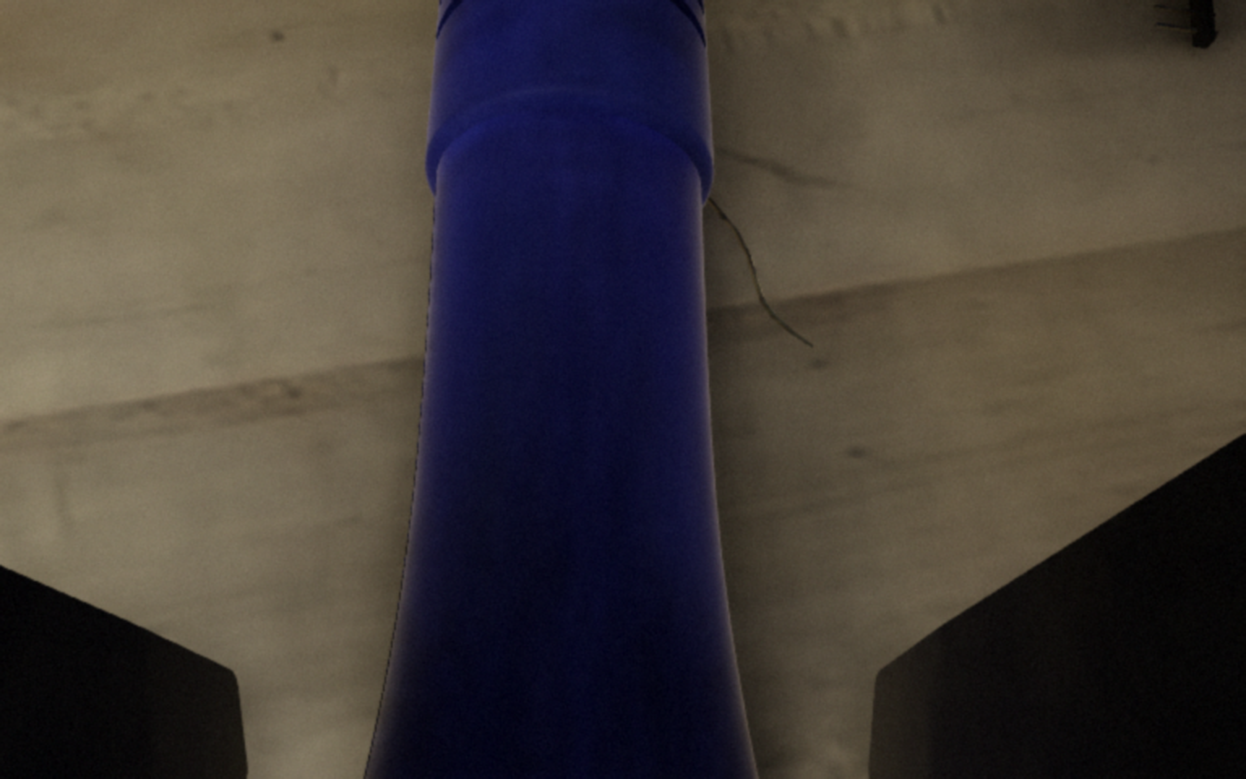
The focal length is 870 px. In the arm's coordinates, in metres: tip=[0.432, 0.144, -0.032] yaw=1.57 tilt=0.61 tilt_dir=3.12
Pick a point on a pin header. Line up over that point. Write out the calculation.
Pin header: pixel (1204, 25)
Where the gripper would land: (569, 721)
Error right in the image ≈ 0.103 m
Error up in the image ≈ 0.107 m
Image right, in the arm's axes = (cos(yaw), sin(yaw)) = (cos(1.57), sin(1.57)) = (0.001, 1.000)
Image up, in the arm's axes = (-sin(yaw), cos(yaw)) = (-1.000, 0.001)
Move = error right × image right + error up × image up = 0.103 × (0.001, 1.000) + 0.107 × (-1.000, 0.001) = (-0.107, 0.103) m
Goal = tip + move = (0.432, 0.144) + (-0.107, 0.103) = (0.325, 0.247) m
Length of the move = √((-0.107)² + 0.103²) = 0.149 m
Lined up to begin with (within 0.02 m)? 0.149 ≥ 0.02, so no
